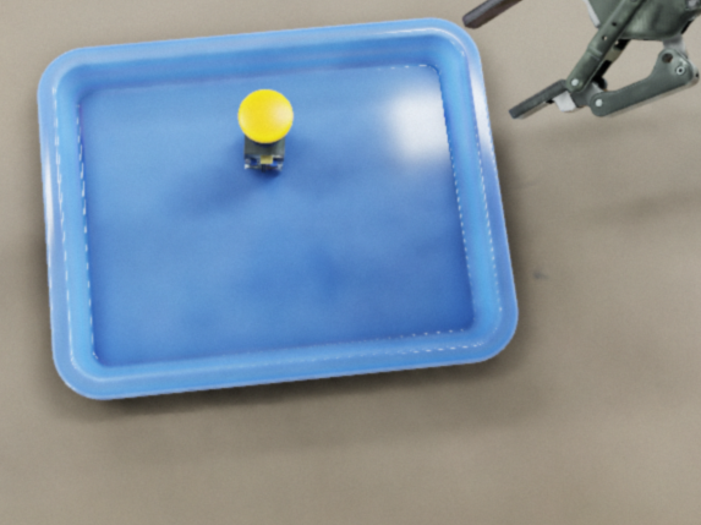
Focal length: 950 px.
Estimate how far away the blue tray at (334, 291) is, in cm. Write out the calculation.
True size ≈ 33.2 cm
Edge pixels: (45, 228), (498, 183)
Size in pixels = sqrt((498 - 45)^2 + (228 - 183)^2) = 455 px
Distance from the camera = focal length * true size / size in pixels = 950 * 33.2 / 455 = 69.3 cm
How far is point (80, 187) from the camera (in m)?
0.718
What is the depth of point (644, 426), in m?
0.700
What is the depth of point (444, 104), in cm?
74.0
